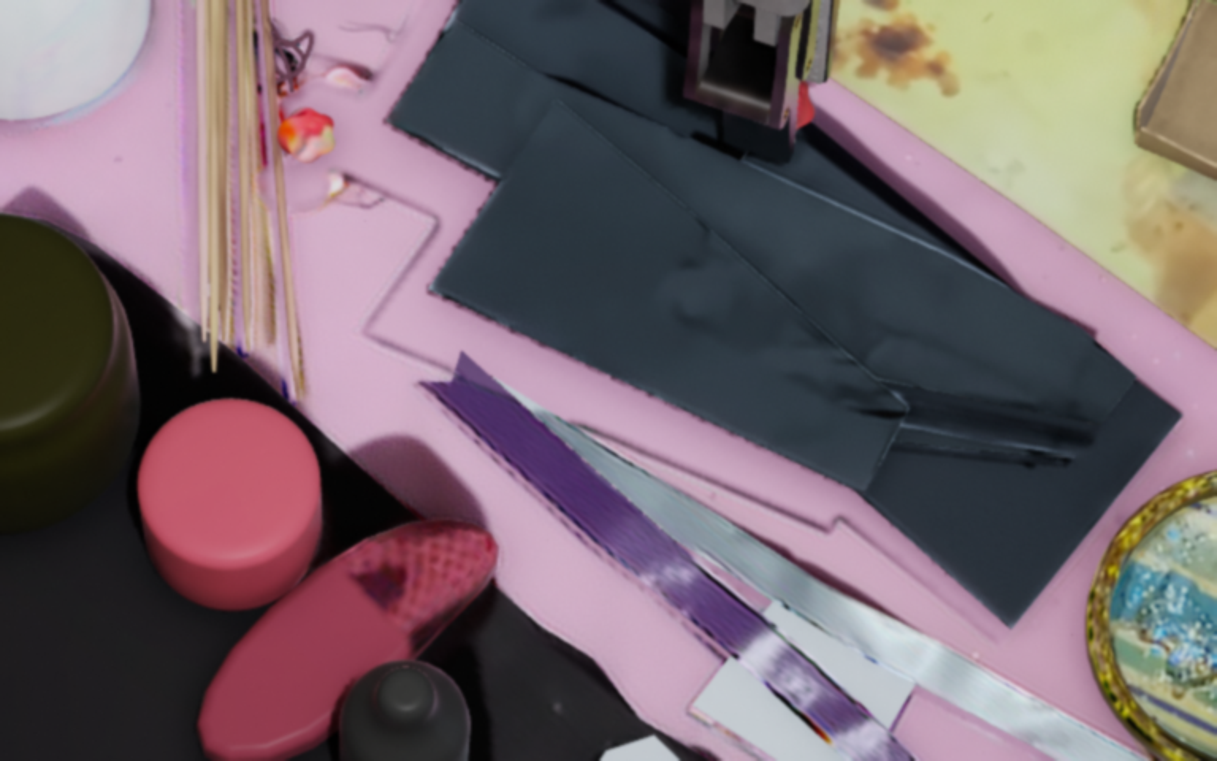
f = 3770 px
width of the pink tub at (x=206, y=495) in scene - 6 cm.
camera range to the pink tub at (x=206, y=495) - 120 cm.
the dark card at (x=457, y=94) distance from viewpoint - 129 cm.
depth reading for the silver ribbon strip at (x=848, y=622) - 125 cm.
